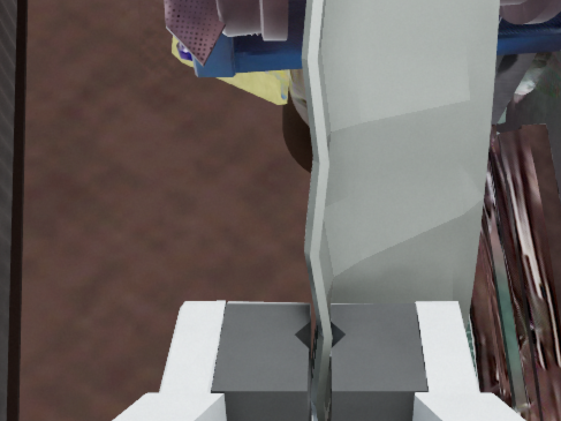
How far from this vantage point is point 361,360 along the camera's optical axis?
8.4 centimetres

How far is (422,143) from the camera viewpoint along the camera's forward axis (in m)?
0.10

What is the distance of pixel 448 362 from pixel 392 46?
1.42 inches

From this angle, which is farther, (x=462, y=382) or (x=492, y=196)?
(x=492, y=196)

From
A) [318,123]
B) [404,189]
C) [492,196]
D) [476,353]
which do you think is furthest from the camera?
[492,196]

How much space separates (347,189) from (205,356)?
0.03 meters

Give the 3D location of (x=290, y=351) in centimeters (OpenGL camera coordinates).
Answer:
(0.1, -1.5, -8.6)

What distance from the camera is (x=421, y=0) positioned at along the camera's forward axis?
0.315ft

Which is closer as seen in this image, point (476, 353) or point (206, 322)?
point (206, 322)

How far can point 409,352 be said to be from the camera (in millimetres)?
85

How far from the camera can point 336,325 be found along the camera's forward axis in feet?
0.29

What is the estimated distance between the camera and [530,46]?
2.944 feet

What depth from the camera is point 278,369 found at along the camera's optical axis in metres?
0.08

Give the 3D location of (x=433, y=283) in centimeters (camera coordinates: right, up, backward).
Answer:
(2.1, -1.0, -11.3)

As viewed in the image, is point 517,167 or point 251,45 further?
point 517,167

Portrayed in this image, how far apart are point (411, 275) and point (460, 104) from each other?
0.02 metres

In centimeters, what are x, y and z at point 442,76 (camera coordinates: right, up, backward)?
(2.0, 1.6, -10.1)

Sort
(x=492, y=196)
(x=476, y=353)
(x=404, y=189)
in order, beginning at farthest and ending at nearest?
(x=492, y=196), (x=476, y=353), (x=404, y=189)

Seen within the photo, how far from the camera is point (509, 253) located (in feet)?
2.98

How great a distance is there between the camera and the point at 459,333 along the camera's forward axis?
0.09m

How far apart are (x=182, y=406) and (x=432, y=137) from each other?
0.150 feet

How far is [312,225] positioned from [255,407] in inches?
0.74

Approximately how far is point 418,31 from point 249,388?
0.04 m
